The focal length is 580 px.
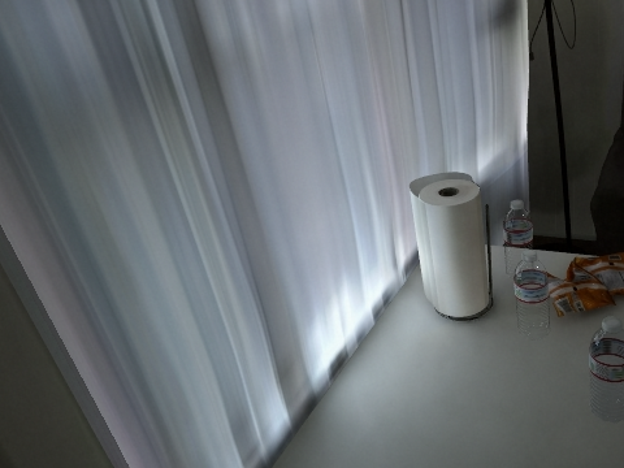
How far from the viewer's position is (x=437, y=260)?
1.191 meters

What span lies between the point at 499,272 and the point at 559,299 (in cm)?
21.5

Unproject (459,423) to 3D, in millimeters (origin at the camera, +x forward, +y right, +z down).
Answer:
(1008, 263, 335)

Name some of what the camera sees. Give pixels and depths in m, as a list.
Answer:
- white paper towel roll (454, 202): 1.120 m
- orange snack bag (579, 289): 1.189 m
- water bottle (606, 386): 0.899 m

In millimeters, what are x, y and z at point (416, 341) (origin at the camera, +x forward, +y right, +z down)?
(1222, 226, 230)

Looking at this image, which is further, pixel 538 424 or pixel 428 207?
pixel 428 207

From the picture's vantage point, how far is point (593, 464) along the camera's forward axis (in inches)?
34.64

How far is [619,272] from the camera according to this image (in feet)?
4.043

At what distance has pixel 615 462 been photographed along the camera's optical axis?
87.5cm

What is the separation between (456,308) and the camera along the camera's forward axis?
1.226 m

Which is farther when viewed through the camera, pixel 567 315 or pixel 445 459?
pixel 567 315

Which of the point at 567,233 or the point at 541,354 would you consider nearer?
the point at 541,354

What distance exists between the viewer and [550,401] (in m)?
1.005

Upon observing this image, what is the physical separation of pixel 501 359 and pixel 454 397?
135 millimetres

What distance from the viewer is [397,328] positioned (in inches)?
50.13

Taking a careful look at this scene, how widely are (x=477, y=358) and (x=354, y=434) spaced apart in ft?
0.974

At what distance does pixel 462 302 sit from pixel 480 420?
11.08 inches

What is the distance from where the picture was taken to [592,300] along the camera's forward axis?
1.179 meters
